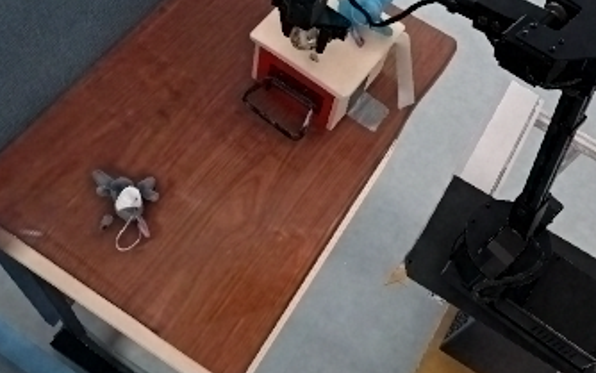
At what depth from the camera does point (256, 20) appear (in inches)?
38.14

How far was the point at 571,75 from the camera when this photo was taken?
0.498 metres

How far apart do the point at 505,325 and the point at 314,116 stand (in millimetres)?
359

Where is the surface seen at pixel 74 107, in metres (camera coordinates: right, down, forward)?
(-0.292, -0.104, 0.870)

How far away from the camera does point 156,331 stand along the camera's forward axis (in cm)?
76.3

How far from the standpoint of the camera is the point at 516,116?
942 millimetres

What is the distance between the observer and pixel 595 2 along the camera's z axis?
499mm

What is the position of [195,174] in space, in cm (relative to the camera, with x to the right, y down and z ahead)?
(-13.0, -1.7, 85.0)

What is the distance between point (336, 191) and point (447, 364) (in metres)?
0.641

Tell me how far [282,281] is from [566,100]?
407 mm

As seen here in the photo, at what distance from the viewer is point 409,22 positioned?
100.4 centimetres

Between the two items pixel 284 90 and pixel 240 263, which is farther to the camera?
pixel 284 90

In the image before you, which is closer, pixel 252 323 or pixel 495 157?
pixel 252 323

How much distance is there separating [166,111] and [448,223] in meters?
0.400

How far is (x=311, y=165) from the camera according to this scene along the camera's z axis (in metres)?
0.875

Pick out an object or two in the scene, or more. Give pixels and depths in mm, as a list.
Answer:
- drawer (311, 104): 862 mm
- grey plush toy (131, 197): 780 mm

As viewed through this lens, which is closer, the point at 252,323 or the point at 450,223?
the point at 252,323

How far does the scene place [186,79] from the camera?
0.910 metres
